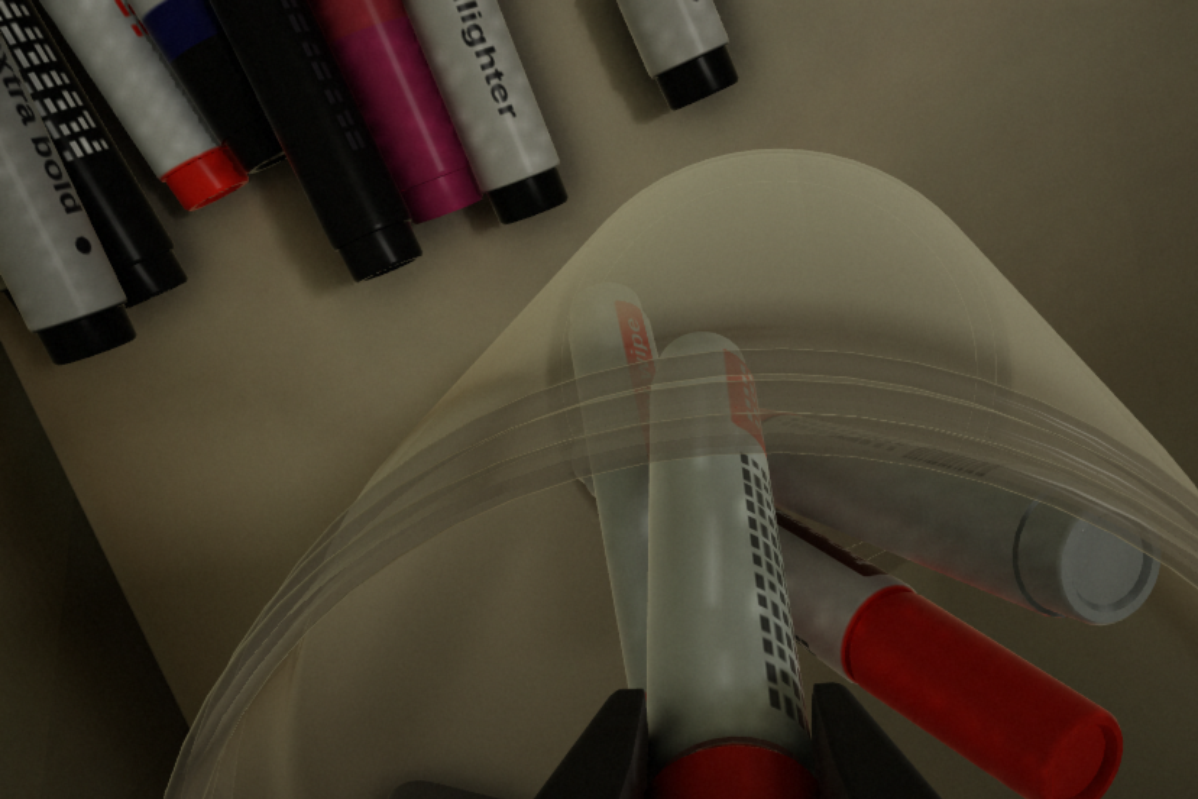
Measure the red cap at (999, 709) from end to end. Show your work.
Actual span: about 4.1 cm
Edges: (863, 619), (1110, 784)
Apparent span = sqrt((1110 - 863)^2 + (784 - 619)^2) = 297 px
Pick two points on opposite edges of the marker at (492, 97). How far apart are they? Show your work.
Actual span: about 1.7 cm
Edges: (450, 115), (529, 82)
Apparent span = sqrt((529 - 450)^2 + (115 - 82)^2) = 86 px
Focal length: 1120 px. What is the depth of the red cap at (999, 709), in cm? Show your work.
Distance = focal length * actual span / apparent span = 1120 * 4.1 / 297 = 15.5 cm
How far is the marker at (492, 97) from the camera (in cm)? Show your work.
Distance = focal length * actual span / apparent span = 1120 * 1.7 / 86 = 22.1 cm
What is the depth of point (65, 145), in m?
0.22
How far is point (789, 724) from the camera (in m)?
0.11
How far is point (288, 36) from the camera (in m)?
0.20
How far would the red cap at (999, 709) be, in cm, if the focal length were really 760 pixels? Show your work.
Distance = focal length * actual span / apparent span = 760 * 4.1 / 297 = 10.5 cm
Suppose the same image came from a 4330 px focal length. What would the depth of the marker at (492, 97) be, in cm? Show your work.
Distance = focal length * actual span / apparent span = 4330 * 1.7 / 86 = 85.6 cm
